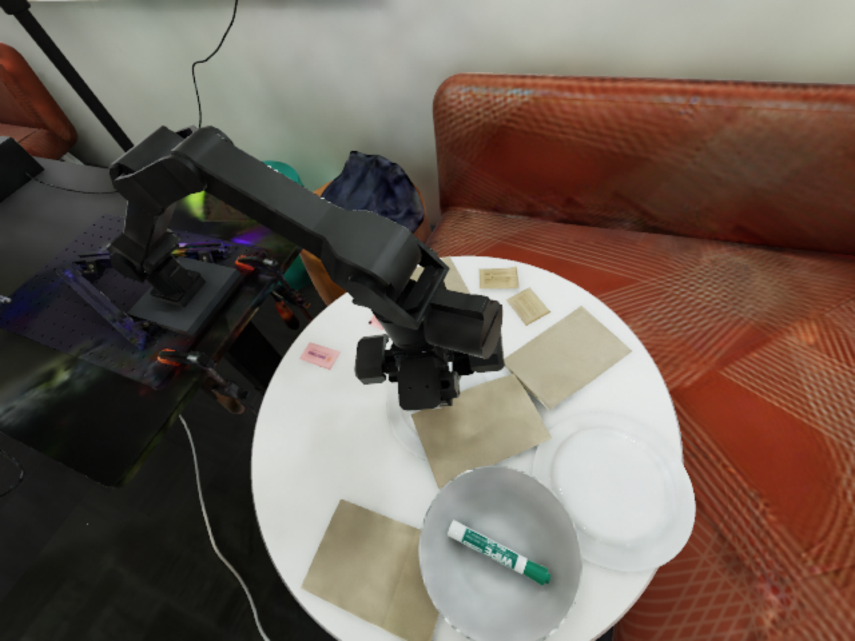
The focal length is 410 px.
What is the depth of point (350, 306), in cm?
73.9
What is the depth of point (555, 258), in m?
1.086
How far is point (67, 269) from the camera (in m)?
0.789
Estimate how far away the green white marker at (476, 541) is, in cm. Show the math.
Physical span: about 9.1 cm
Edge pixels: (450, 527), (524, 566)
Span in the image = sqrt((524 - 450)^2 + (566 - 527)^2) = 84 px
Distance = focal length * physical span / span in the image = 410 * 9.1 / 84 = 44.4 cm
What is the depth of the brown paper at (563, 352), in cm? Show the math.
Physical span: about 10.6 cm
Edge pixels: (547, 328), (586, 384)
Span in the image = sqrt((586 - 547)^2 + (384 - 328)^2) = 68 px
Distance = focal length * physical span / span in the image = 410 * 10.6 / 68 = 63.9 cm
